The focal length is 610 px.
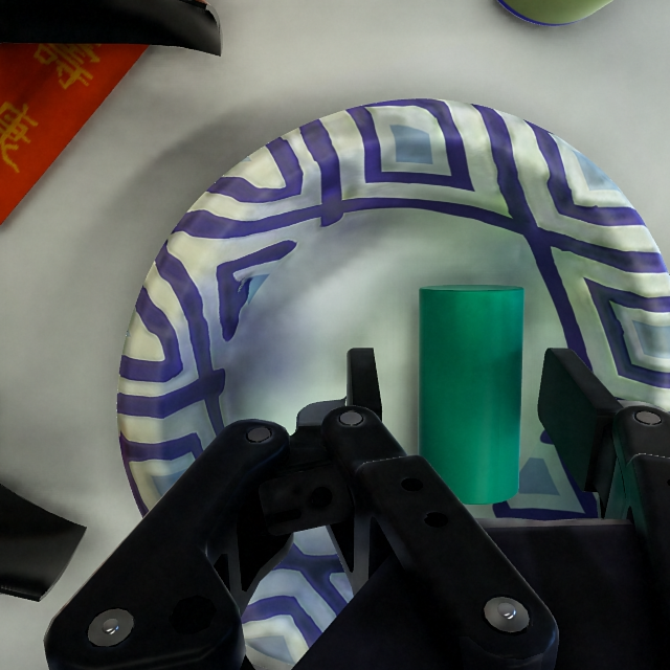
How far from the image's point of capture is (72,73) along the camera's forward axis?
0.159 m

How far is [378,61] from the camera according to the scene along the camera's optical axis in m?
0.177

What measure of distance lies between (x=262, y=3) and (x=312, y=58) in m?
0.020

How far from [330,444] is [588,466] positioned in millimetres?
61

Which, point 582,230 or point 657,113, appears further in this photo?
point 657,113

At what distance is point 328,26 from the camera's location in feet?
0.570

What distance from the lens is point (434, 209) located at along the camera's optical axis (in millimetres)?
176

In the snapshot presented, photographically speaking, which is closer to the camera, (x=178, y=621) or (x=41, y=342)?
(x=178, y=621)

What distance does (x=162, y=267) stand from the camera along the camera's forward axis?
0.451 feet

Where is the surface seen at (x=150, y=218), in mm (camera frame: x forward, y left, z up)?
(172, 52, 33)

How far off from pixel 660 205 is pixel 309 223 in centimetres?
12.0

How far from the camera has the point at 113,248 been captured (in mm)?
171

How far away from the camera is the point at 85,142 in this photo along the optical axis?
0.166m

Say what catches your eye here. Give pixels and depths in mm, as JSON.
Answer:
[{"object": "green cylinder", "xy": [472, 365], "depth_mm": 162}]

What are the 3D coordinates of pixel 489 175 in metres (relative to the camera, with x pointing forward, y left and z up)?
(0.157, -0.040, 0.041)

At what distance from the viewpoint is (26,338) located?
17.0cm

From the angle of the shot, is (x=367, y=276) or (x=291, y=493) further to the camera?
(x=367, y=276)

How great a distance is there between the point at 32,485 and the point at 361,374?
0.339ft
